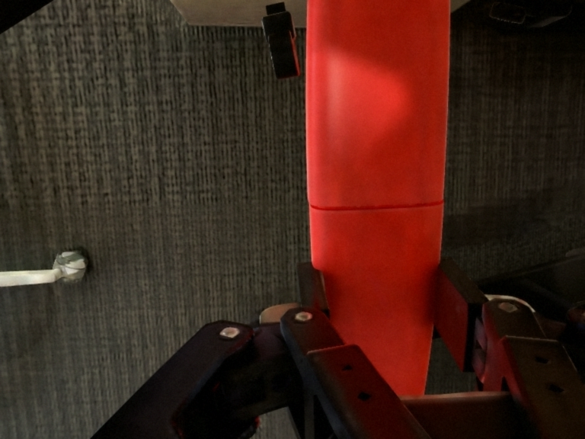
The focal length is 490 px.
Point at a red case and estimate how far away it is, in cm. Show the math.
Pixel: (353, 130)
Opposite edges: (306, 103), (447, 103)
Apparent size = 447 − 306 = 141 px
True size ≈ 4.1 cm
Distance = focal length × true size ÷ apparent size = 490 × 4.1 ÷ 141 = 14.2 cm
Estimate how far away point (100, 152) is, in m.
0.89
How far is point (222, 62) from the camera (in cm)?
87.3
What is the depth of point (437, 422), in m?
0.09
